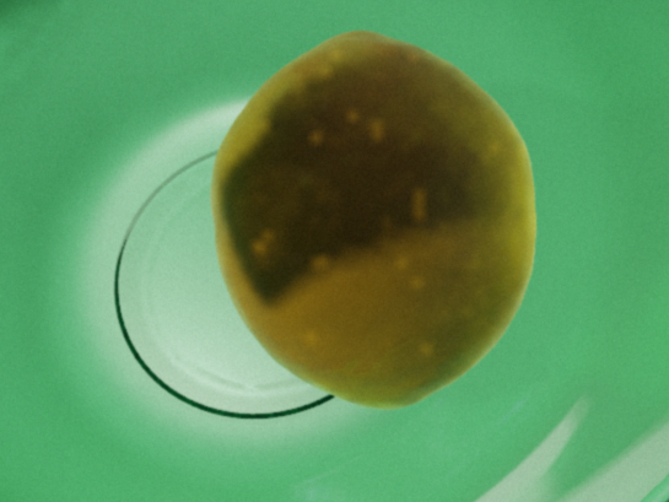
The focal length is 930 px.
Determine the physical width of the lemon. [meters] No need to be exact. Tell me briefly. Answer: About 0.05 m.
